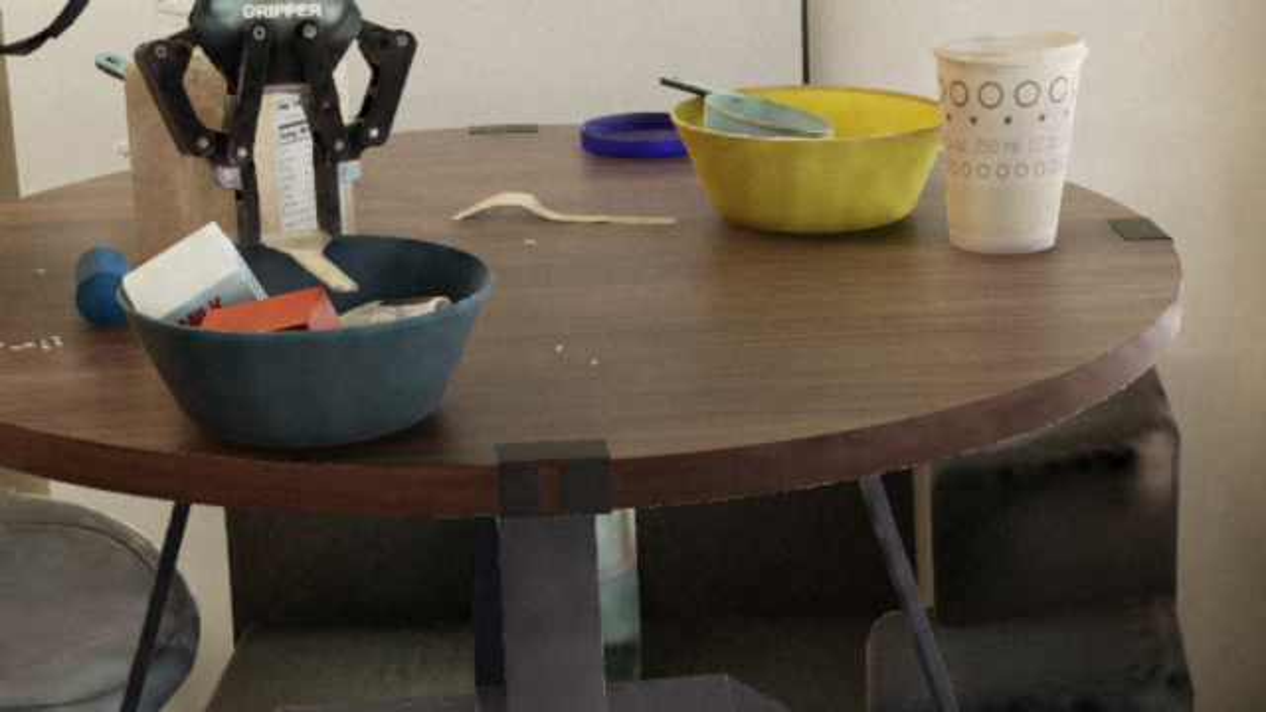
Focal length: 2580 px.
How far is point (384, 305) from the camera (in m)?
1.264
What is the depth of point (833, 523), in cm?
276.3
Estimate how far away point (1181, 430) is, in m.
3.082
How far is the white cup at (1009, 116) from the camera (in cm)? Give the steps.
True size ≈ 13.7 cm
Edge pixels: (1009, 31), (1009, 252)
Apparent size = 252 - 31 = 221 px
Depth = focal length · true size / apparent size = 2580 · 13.7 / 221 = 159.9 cm
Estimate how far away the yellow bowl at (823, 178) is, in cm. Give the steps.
True size ≈ 14.8 cm
Edge pixels: (690, 159), (935, 159)
Apparent size = 935 - 690 = 245 px
Depth = focal length · true size / apparent size = 2580 · 14.8 / 245 = 155.9 cm
